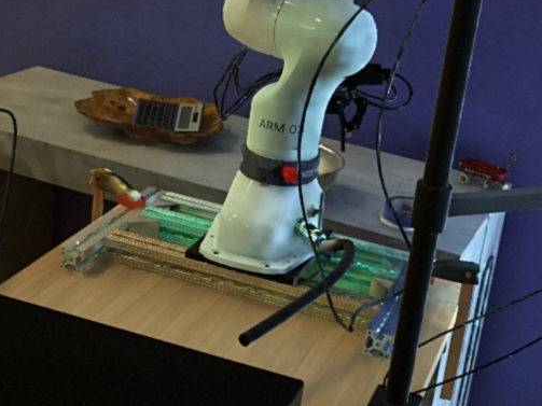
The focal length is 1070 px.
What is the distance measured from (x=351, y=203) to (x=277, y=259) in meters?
0.509

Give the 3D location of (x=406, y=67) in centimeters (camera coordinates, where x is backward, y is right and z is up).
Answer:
(-231.2, 29.5, 29.5)

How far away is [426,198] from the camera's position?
3.981ft

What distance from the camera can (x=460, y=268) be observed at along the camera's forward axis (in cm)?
160.2

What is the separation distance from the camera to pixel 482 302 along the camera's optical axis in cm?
227.7

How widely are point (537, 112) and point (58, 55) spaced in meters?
1.163

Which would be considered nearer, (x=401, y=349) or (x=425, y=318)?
(x=401, y=349)

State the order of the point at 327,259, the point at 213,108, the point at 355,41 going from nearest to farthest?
the point at 355,41
the point at 327,259
the point at 213,108

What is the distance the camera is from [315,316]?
1.547 m

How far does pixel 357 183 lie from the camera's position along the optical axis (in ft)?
7.067

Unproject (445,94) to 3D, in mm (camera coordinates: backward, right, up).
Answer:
(-1174, 193, 120)

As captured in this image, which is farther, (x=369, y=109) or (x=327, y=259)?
(x=369, y=109)

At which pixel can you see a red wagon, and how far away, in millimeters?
(490,176), 2185 millimeters

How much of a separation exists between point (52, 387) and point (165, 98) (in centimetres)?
130.4

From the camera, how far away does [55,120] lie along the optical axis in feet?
7.551

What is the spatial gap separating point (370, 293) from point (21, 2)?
1.404 m

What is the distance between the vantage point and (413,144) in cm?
236.2

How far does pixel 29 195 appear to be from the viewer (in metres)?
2.664
